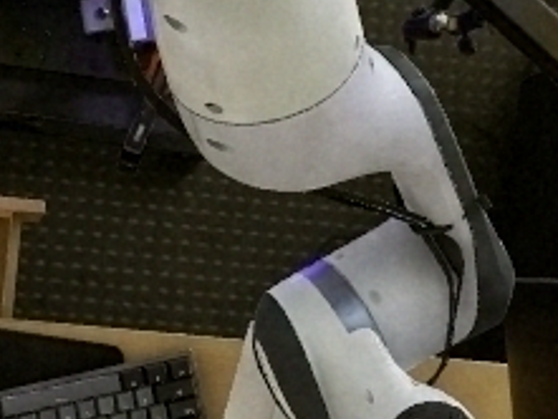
How far is the surface at 324,147 from where the picture was taken? Tell me briefly. The camera is 77.2 cm from the surface at 324,147.
Compute the depth of the surface at 334,165 in camera coordinates. Tell me briefly. It's about 79.0 cm away.
How far does the surface at 400,268 lie from the point of view of this shot? Tell me briefly. Maybe 93.9 cm.
What's the depth to the surface at 551,359? Tell me briefly. Depth: 114.8 cm.
